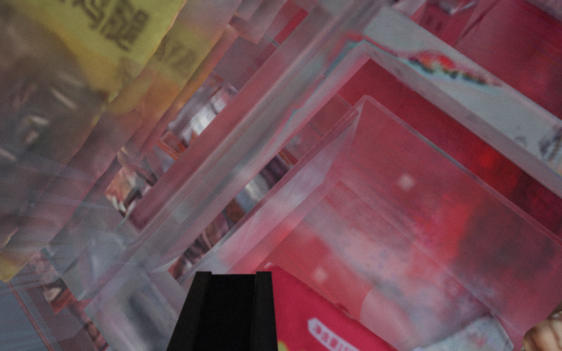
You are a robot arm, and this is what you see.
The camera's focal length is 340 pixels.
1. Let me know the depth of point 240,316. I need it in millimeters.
92 mm.
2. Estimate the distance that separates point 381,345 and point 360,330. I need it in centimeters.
1 cm.
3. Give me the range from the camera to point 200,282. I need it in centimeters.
10 cm.
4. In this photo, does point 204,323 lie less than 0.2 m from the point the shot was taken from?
Yep.
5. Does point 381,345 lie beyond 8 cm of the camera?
Yep.
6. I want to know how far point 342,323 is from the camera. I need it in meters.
0.14 m.
